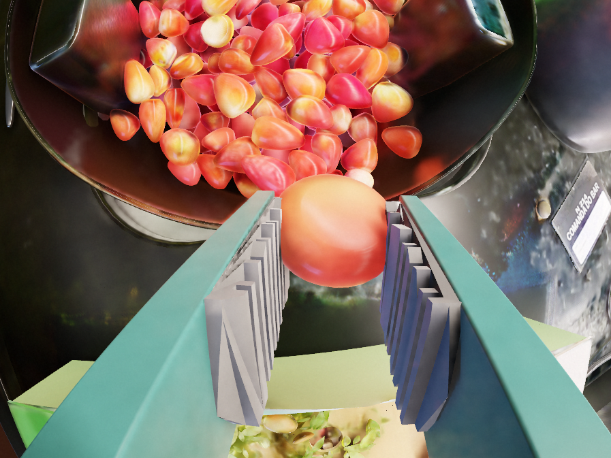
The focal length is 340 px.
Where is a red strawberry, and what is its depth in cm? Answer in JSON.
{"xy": [353, 246], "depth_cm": 6.5}
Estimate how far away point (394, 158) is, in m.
0.275
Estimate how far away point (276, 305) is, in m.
0.061
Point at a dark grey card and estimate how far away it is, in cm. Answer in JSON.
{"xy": [580, 213], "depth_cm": 25.5}
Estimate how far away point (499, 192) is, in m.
0.236
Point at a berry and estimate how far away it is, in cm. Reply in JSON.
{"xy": [357, 99], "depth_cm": 20.9}
